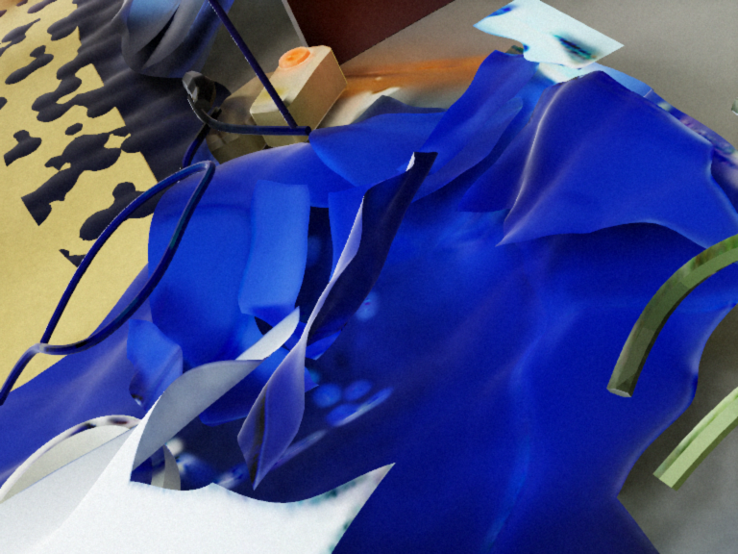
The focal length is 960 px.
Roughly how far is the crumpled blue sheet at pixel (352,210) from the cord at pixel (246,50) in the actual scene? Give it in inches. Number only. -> 5.1
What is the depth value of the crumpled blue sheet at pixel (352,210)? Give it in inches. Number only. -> 15.0
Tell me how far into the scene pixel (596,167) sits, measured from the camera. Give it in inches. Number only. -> 12.0
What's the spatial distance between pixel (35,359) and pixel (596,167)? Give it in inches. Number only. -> 11.7
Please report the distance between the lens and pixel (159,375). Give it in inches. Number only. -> 14.2
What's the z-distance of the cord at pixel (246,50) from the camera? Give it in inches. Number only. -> 18.4
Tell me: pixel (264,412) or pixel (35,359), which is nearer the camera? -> pixel (264,412)
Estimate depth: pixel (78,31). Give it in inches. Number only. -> 33.2
